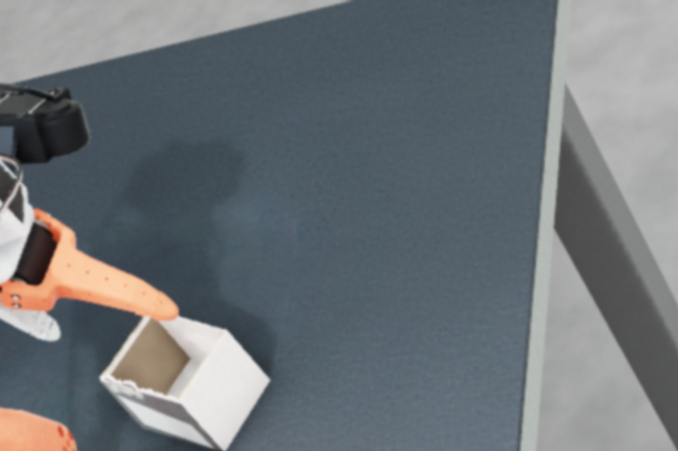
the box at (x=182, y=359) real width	8 cm.
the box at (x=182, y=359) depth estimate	109 cm.
